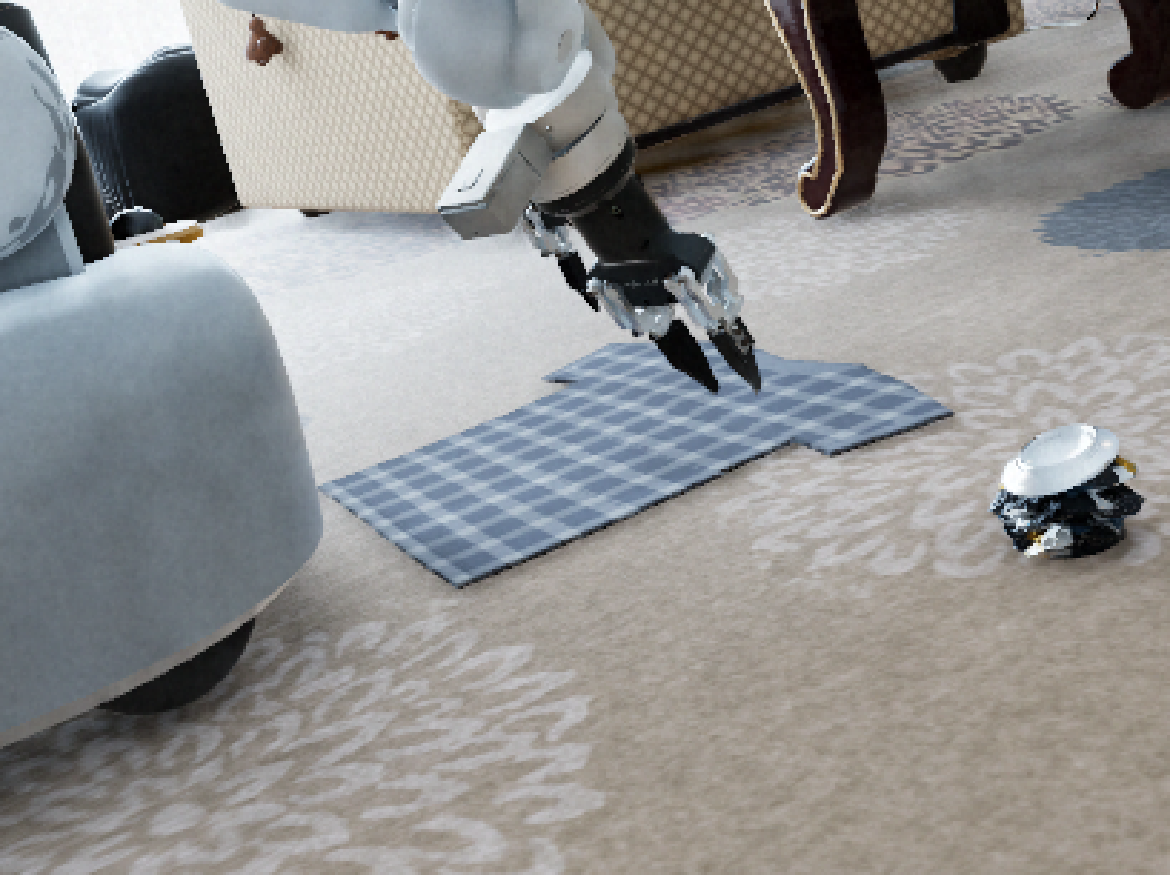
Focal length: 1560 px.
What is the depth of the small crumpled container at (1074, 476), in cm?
81.9
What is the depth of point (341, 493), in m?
1.25
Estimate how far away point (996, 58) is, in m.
2.77
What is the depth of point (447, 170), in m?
2.22
